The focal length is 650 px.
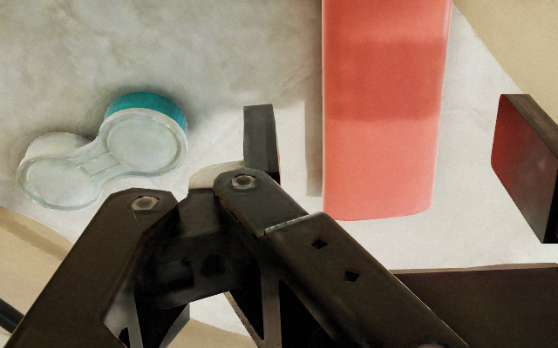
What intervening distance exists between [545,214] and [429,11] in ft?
0.230

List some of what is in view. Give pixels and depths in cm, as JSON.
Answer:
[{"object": "red case", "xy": [396, 115], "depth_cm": 20.7}]

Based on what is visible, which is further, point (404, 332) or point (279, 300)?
point (279, 300)

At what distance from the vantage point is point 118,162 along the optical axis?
22.6 centimetres

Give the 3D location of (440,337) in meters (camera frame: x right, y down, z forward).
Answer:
(0.020, 0.020, 0.080)

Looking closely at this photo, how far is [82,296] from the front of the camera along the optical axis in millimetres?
96

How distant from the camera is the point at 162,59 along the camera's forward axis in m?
0.211

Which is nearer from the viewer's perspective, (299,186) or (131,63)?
(131,63)

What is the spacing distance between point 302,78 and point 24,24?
8.9 centimetres

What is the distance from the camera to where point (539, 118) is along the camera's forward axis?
5.90 inches

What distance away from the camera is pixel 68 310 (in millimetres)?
93

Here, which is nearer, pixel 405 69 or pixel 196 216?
pixel 196 216

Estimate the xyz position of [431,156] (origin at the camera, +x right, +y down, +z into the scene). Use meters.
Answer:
(0.052, -0.006, 0.223)

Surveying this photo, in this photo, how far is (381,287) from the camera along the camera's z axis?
89 millimetres

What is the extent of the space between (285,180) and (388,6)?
0.092 m

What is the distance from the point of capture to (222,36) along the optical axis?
205 millimetres

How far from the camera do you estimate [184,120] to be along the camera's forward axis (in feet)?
0.736
